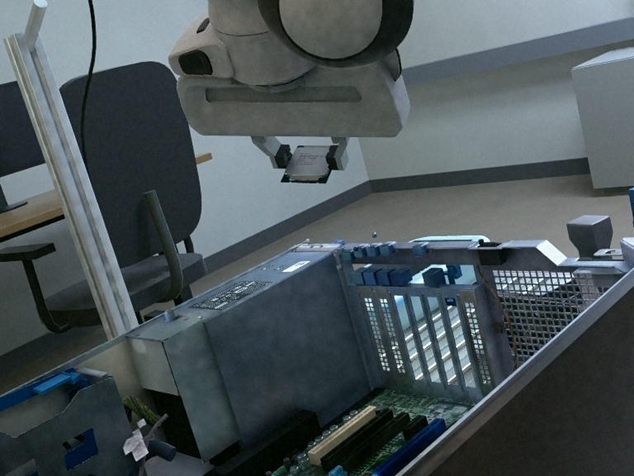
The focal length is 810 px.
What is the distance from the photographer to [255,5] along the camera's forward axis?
1.955 feet

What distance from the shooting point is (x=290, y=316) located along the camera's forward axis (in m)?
0.75

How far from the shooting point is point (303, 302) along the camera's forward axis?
762 mm

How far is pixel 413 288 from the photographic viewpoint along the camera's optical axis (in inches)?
28.93

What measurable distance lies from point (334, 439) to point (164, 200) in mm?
1813

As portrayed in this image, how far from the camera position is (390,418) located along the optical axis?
0.73m

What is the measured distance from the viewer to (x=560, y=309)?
0.74 meters

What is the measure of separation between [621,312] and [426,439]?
0.824ft

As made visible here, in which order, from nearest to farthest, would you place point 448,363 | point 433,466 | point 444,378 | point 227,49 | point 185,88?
point 433,466
point 227,49
point 185,88
point 444,378
point 448,363

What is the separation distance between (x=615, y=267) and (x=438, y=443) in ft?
0.90

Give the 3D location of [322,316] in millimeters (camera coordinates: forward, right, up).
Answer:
(778, 5, -76)

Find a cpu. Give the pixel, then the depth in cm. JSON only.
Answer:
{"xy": [313, 172], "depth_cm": 73.9}

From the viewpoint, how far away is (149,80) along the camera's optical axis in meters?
2.35

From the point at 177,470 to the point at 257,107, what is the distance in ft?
1.10

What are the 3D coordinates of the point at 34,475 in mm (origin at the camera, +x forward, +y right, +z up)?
(637, -223, -188)

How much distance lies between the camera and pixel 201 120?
2.384ft

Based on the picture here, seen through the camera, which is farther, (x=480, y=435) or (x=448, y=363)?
(x=448, y=363)

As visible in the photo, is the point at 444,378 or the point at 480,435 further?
the point at 444,378
